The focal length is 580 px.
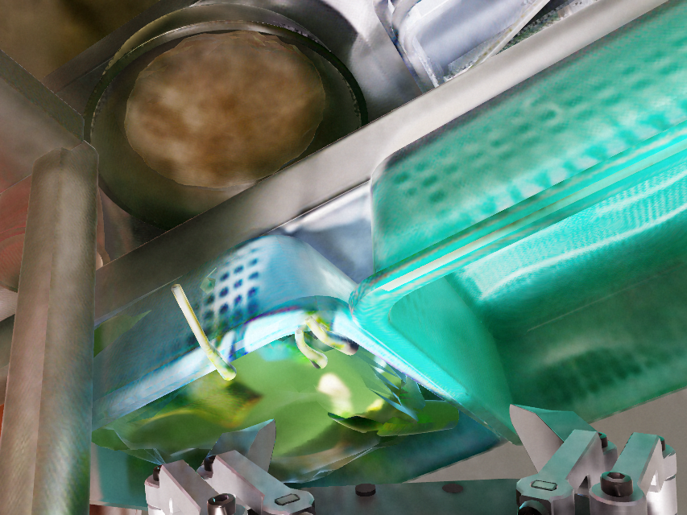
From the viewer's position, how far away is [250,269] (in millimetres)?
330

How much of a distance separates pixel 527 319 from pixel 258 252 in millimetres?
308

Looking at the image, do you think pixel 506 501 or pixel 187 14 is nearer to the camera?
pixel 506 501

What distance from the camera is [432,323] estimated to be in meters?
0.364

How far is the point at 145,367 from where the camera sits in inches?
12.71

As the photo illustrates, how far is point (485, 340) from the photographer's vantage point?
0.504 m

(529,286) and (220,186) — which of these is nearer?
(529,286)

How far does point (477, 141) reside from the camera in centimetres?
29.6

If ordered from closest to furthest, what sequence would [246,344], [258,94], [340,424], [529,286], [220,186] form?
1. [246,344]
2. [340,424]
3. [529,286]
4. [258,94]
5. [220,186]

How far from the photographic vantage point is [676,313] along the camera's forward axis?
1.673 ft

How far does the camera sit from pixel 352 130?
0.642m

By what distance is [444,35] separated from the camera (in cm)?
50.3

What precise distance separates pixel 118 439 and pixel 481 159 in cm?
29.2

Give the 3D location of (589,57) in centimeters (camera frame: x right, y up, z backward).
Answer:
(12.1, 9.9, -28.9)

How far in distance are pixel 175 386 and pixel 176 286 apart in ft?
0.335

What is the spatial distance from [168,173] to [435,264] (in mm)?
477

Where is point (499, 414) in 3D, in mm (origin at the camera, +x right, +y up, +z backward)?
(121, -122, -455)
